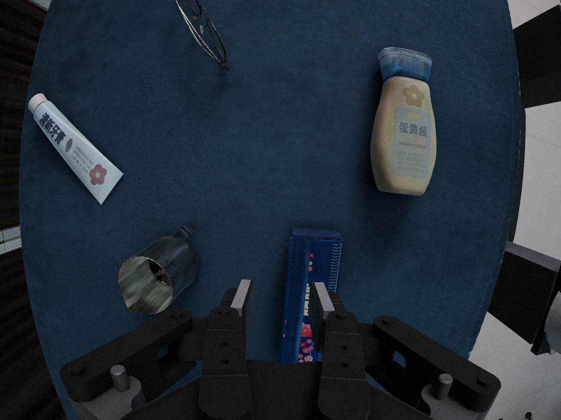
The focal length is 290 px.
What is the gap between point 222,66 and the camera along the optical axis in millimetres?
281

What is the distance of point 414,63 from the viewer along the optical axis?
251 mm

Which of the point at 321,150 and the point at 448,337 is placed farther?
the point at 448,337

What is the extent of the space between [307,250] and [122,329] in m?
0.28

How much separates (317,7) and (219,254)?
0.31m

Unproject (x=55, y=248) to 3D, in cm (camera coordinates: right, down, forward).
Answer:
(-32.2, 5.5, 32.6)

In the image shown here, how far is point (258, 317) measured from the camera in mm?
333

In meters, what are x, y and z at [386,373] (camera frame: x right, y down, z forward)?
(0.042, 0.065, 0.098)

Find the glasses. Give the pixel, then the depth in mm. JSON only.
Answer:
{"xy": [194, 7], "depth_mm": 275}

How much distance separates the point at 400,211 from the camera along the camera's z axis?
1.030ft

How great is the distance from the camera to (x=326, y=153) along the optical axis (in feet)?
1.00

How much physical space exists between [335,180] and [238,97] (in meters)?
0.14

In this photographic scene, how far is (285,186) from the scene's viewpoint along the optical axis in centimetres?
31.1

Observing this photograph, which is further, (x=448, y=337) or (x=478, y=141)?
(x=448, y=337)

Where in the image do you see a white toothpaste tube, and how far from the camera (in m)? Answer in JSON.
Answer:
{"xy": [87, 169], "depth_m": 0.300}

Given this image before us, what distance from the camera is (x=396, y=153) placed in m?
0.26

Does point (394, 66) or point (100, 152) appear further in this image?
point (100, 152)

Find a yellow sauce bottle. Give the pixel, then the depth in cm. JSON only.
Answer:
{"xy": [400, 168], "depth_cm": 26.2}

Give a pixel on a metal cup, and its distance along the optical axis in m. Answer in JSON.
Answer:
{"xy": [170, 266], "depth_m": 0.258}

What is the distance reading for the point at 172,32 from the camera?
0.943 ft

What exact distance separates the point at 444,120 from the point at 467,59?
0.10 metres
